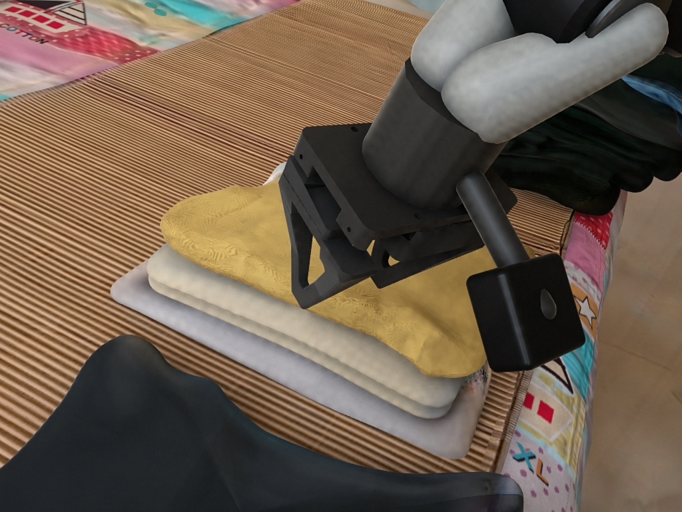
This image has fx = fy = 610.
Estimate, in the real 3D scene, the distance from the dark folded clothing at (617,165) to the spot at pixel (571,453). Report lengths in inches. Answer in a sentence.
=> I get 16.8 in.
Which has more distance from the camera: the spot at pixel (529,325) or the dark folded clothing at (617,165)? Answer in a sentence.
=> My answer is the dark folded clothing at (617,165).
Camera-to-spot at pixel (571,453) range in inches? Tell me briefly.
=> Looks like 20.6 in.
